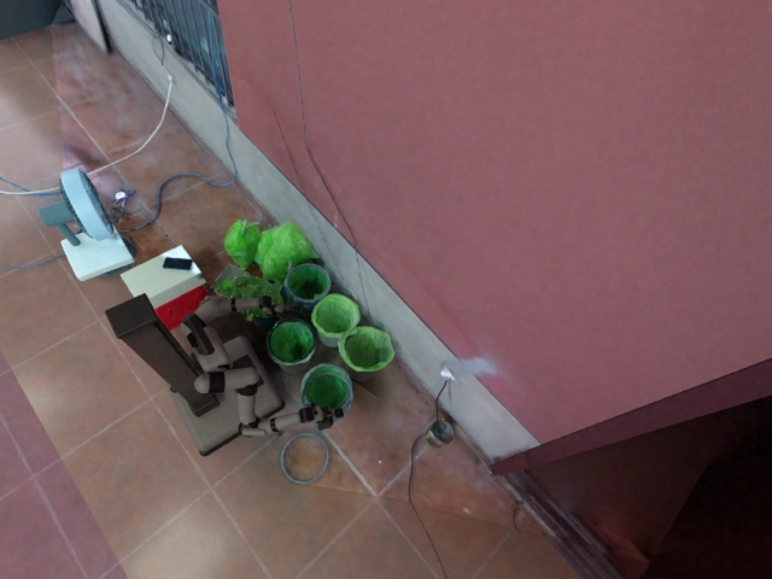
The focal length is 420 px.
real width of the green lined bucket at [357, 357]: 0.28 metres
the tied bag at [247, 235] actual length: 0.31 metres
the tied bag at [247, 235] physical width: 0.21 metres
